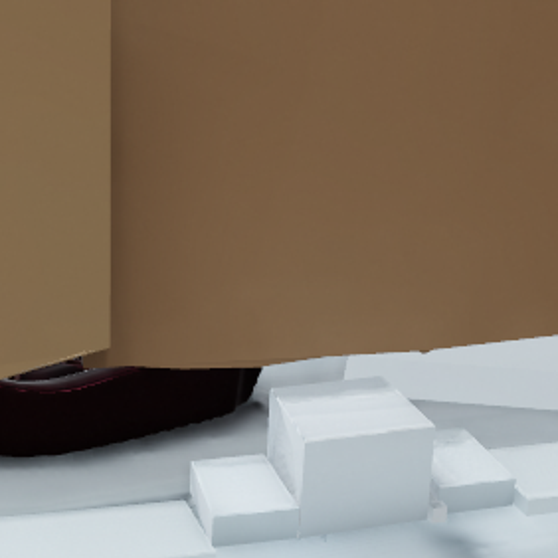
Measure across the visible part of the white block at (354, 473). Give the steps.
True span ≈ 6.7 cm
Opposite edges: (343, 379), (361, 528)
Apparent span = √((361 − 343)² + (528 − 379)²) = 150 px
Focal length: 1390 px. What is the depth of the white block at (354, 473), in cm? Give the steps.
Distance from the camera = focal length × true span / apparent span = 1390 × 6.7 / 150 = 62.1 cm
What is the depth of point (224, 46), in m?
0.531
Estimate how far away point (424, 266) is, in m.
0.585
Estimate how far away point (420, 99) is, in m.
0.561
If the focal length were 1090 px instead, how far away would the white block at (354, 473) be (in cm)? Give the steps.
Distance from the camera = focal length × true span / apparent span = 1090 × 6.7 / 150 = 48.7 cm
